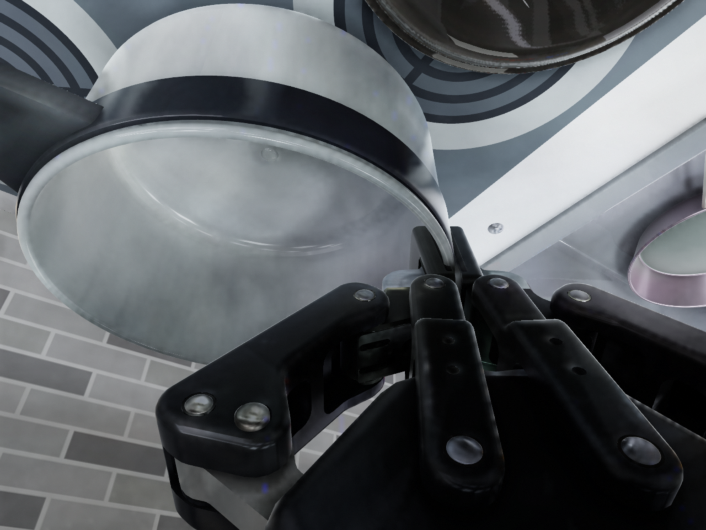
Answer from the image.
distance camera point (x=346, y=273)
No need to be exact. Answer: about 22 cm
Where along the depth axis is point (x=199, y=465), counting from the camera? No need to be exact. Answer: about 9 cm
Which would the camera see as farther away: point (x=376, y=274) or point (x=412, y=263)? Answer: point (x=376, y=274)
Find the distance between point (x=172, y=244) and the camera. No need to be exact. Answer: about 21 cm
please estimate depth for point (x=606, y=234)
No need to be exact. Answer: about 36 cm
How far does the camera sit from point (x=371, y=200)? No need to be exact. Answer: about 21 cm
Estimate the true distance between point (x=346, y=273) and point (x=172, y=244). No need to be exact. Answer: about 7 cm
